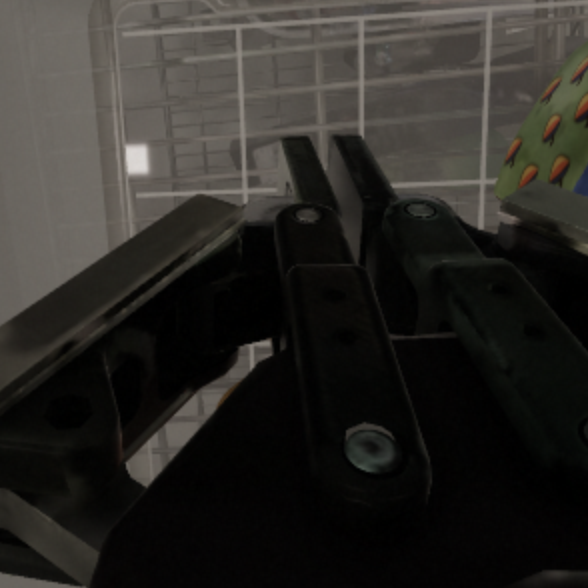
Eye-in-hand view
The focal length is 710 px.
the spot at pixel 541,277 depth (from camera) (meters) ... 0.13
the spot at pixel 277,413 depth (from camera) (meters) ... 0.09
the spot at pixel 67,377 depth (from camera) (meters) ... 0.09
